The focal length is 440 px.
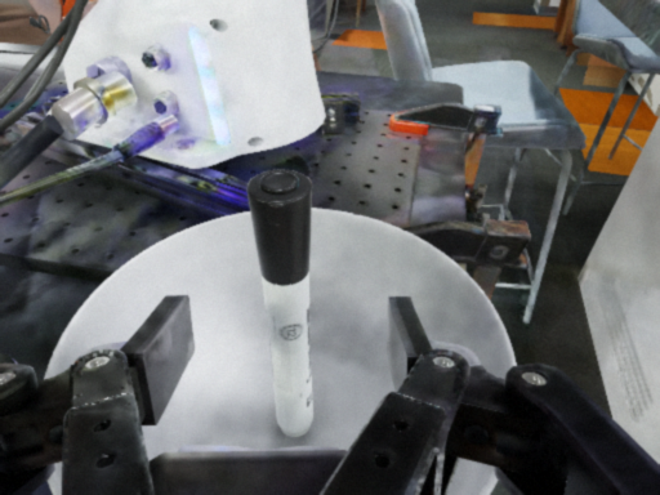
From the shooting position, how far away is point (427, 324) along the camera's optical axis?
219 millimetres

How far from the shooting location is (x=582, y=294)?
1467 millimetres

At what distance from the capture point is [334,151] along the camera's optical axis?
409 mm

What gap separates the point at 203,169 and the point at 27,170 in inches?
6.71

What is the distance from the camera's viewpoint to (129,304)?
20.1 centimetres

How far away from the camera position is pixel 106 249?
0.967 ft

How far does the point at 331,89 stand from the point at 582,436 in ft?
1.81

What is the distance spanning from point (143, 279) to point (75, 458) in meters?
0.15

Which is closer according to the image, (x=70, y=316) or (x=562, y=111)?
(x=70, y=316)

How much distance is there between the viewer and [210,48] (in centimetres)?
27.4

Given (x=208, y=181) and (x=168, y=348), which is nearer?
(x=168, y=348)

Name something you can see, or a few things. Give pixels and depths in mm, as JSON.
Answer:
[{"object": "stool", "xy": [489, 84], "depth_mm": 1325}]

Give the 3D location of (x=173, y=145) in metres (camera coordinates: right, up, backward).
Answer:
(-0.111, 0.073, -0.313)

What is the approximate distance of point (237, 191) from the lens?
316mm

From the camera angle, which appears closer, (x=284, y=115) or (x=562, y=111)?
(x=284, y=115)

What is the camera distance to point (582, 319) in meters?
1.42

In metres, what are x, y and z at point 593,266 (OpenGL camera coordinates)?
(0.847, -0.060, -1.415)

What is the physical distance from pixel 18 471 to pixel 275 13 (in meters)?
0.28
